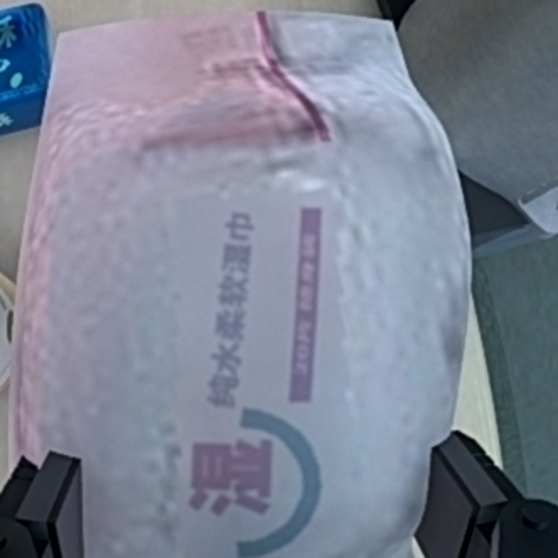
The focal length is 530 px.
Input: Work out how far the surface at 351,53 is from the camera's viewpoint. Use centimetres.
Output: Around 12.6 centimetres.
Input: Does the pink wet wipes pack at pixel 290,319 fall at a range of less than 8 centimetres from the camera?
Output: no
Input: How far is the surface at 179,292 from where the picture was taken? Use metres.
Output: Around 0.093 metres.
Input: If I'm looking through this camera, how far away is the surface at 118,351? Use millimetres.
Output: Estimated at 91 millimetres.
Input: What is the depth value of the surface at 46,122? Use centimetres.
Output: It's 11.1 centimetres away.
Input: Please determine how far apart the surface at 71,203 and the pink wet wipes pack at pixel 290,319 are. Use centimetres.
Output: Looks like 4.7 centimetres.
